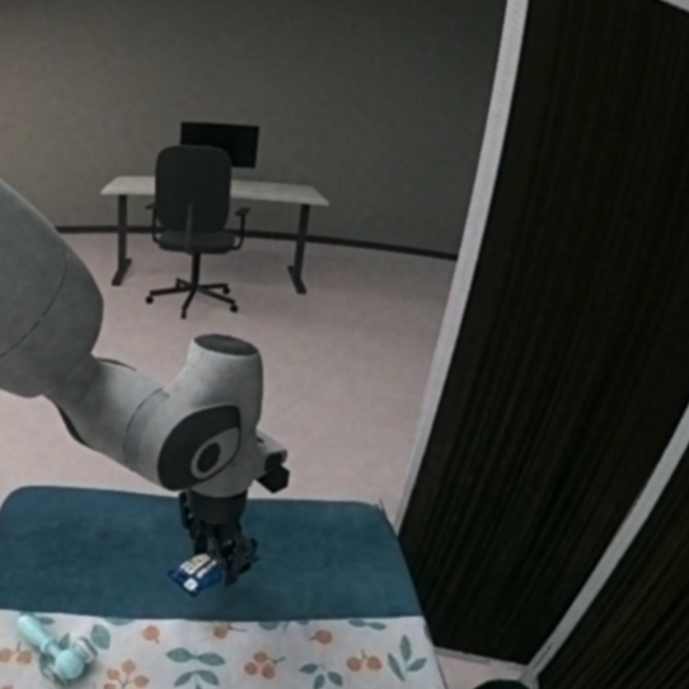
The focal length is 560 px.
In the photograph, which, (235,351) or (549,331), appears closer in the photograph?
(235,351)

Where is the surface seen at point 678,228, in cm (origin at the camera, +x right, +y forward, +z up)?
(56.6, 84.4, 22.3)

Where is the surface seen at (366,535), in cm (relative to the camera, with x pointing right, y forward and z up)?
(4.2, 92.4, -32.5)

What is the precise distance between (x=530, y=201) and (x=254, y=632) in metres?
0.787

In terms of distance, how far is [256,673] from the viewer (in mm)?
632

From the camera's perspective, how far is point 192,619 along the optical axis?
27.23 inches

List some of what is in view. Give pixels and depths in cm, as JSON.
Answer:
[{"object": "pale turquoise toy hammer", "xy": [71, 669], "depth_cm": 54.4}]

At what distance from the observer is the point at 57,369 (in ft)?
1.063

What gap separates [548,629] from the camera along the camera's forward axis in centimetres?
121.9

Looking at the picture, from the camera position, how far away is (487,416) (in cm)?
103.4

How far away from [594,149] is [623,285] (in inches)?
9.20

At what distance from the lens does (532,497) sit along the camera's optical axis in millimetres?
1083

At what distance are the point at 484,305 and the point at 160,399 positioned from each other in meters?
0.624

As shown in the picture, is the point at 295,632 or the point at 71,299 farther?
the point at 295,632

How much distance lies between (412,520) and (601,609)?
0.489 m

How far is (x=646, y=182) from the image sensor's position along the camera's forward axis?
0.829m

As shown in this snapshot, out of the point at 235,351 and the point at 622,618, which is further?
the point at 622,618

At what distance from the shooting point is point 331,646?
0.696m
